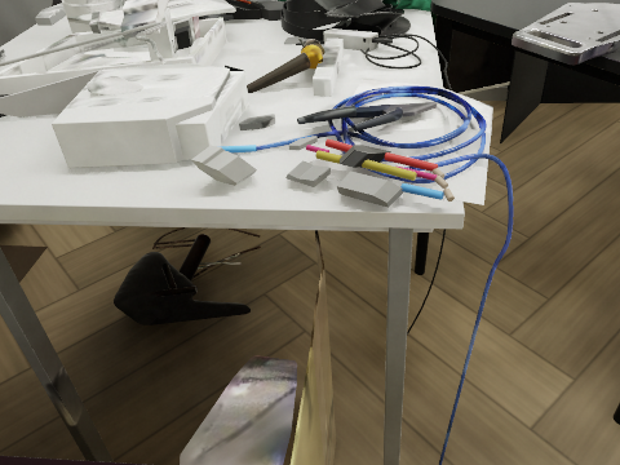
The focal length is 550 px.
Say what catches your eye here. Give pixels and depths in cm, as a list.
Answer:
- silver metal mounting plate (567,45): 86.1 cm
- pliers (388,111): 74.8 cm

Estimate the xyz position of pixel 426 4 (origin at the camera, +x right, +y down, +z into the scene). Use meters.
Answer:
(0.245, -0.477, 1.123)

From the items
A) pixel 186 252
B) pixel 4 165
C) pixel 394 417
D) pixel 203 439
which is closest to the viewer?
pixel 203 439

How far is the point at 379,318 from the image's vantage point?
4.776 feet

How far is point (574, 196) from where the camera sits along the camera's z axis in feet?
5.918

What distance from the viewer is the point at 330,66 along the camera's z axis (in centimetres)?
85.0

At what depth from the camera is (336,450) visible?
118.4 cm

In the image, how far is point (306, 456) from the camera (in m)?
0.739

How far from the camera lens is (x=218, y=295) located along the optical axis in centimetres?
157.0

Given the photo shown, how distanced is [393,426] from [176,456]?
0.544m

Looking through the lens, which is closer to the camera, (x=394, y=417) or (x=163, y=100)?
(x=163, y=100)

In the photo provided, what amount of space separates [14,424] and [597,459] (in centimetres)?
125.3

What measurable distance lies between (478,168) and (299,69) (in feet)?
1.116

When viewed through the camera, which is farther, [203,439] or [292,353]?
[292,353]

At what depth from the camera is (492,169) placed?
1963 mm

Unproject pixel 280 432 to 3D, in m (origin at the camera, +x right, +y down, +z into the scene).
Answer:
(-0.032, 0.237, 0.675)

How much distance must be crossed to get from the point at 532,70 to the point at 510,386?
1.366 meters

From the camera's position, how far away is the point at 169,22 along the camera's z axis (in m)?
0.865
